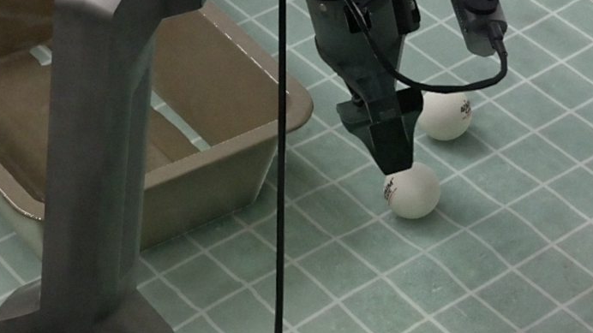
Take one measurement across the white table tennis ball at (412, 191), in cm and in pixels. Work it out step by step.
Real size: about 4.0 cm
Opposite edges: (387, 205), (437, 179)
Size in the image = sqrt((437 - 387)^2 + (205 - 179)^2) = 56 px
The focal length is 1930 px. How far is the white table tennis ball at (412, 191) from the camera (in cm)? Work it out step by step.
Depth = focal length * real size / size in the image = 1930 * 4.0 / 56 = 137.9 cm
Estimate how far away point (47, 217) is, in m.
0.968
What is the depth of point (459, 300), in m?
1.315
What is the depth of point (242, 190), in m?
1.358
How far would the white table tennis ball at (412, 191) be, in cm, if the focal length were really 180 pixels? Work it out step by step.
Depth = focal length * real size / size in the image = 180 * 4.0 / 56 = 12.9 cm
